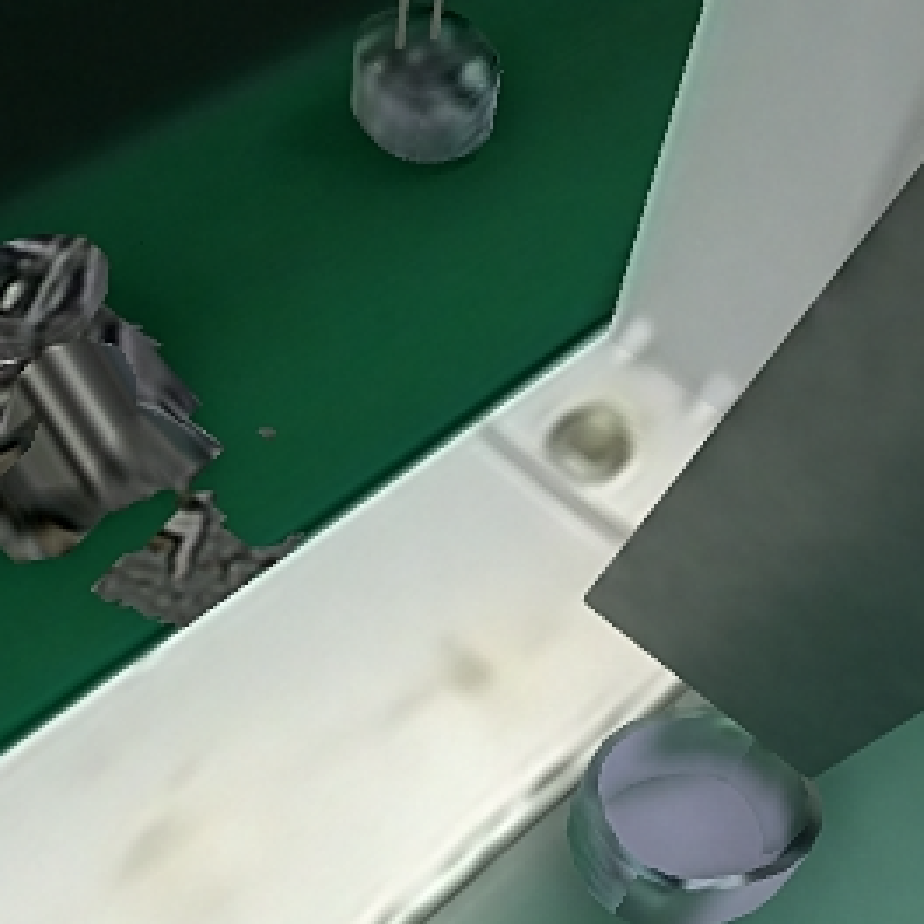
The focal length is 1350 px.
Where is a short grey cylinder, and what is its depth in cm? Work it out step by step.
Location: (708, 796)
Endpoints: (591, 756), (776, 891)
Span in the image = sqrt((776 - 591)^2 + (891 - 756)^2) = 229 px
Physical span: about 2.6 cm
Distance from the camera = focal length * physical span / span in the image = 1350 * 2.6 / 229 = 15.3 cm
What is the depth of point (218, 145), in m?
0.236
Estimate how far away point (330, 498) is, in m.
0.195
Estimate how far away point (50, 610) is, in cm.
18.3
